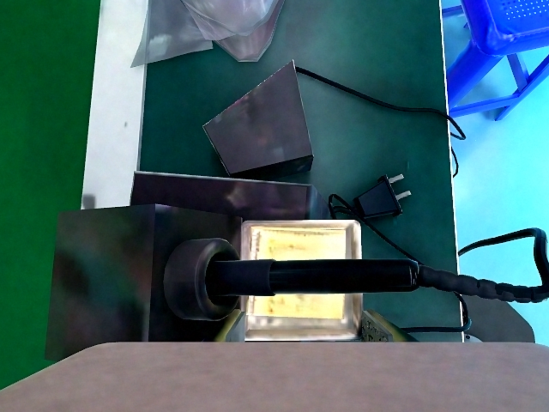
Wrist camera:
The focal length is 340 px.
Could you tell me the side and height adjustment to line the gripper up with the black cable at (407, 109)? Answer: Just 0.107 meters to the right and 0.177 meters up.
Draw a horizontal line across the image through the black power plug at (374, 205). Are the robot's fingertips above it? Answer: No.
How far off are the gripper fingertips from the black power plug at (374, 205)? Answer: Around 0.150 meters, I'd say.
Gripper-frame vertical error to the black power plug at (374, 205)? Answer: The gripper's vertical error to the black power plug at (374, 205), expressed in its own frame, is 0.081 meters up.
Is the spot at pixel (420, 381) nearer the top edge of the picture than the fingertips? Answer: No.
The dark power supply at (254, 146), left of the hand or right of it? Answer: Left, I think.
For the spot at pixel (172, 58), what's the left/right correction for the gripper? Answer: Something like 0.125 meters to the left.
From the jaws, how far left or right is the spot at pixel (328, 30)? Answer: My estimate is 0.033 meters to the right.
